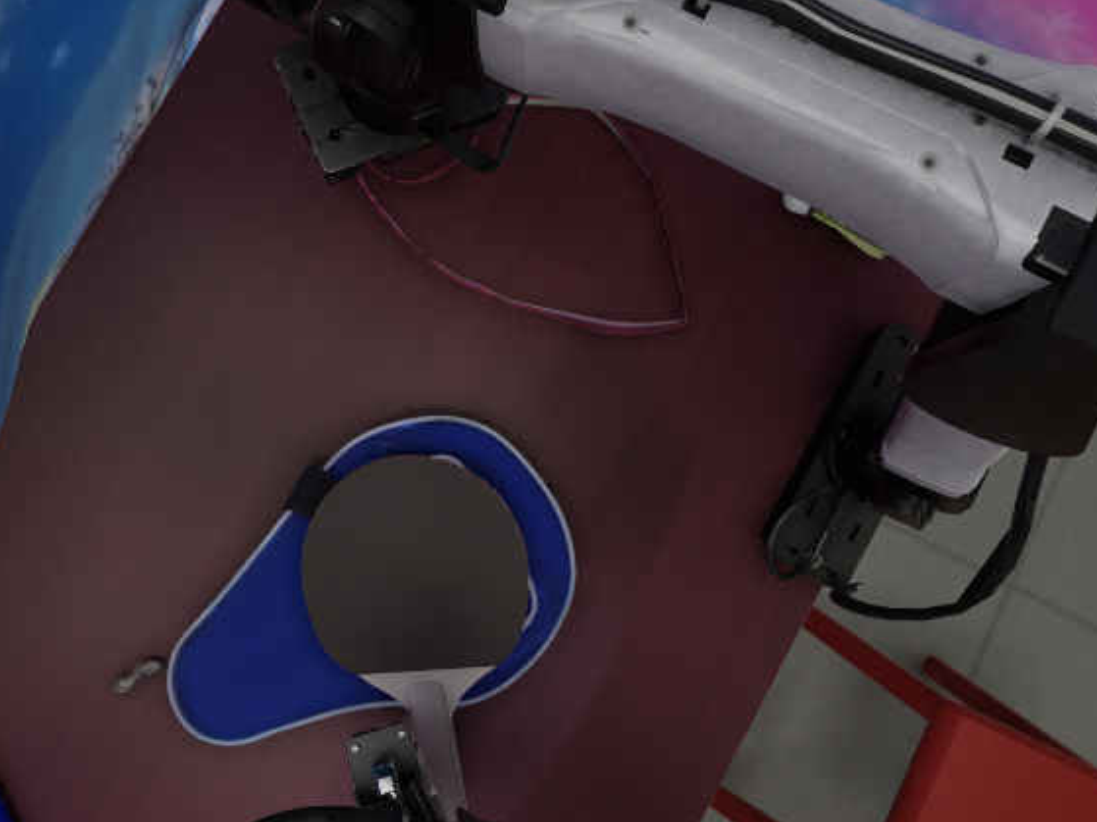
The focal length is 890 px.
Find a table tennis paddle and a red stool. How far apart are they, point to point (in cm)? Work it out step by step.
Table tennis paddle: pixel (428, 613), depth ≈ 59.9 cm
Red stool: pixel (972, 752), depth ≈ 102.2 cm
Difference across the image ≈ 64.4 cm
Depth difference = 102.2 − 59.9 = 42.3 cm
Distance = √(difference across the image² + depth difference²) = √(64.4² + 42.3²) = 77.0 cm
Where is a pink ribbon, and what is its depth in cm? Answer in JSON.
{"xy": [623, 330], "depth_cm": 66.2}
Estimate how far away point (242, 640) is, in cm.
60.5
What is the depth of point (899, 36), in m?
0.248
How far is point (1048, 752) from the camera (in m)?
1.043
